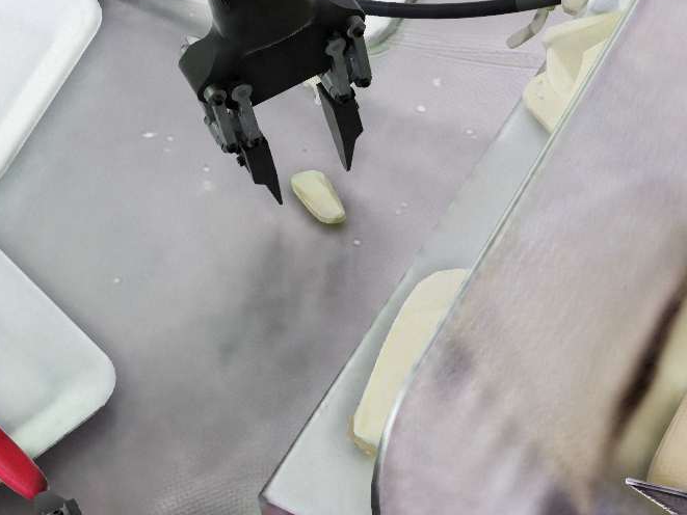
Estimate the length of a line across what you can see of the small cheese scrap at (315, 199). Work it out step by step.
True span ≈ 1.8 cm
Endpoints: (306, 207), (332, 187)
Apparent span = √((332 - 306)² + (207 - 187)²) = 33 px
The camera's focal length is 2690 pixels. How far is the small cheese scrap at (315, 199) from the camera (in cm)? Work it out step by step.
Distance = focal length × true span / apparent span = 2690 × 1.8 / 33 = 146.7 cm
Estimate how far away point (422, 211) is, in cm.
141.4
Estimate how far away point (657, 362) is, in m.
0.973
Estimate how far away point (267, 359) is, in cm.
136.4
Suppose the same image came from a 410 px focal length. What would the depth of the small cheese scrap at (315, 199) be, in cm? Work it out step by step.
Distance = focal length × true span / apparent span = 410 × 1.8 / 33 = 22.4 cm
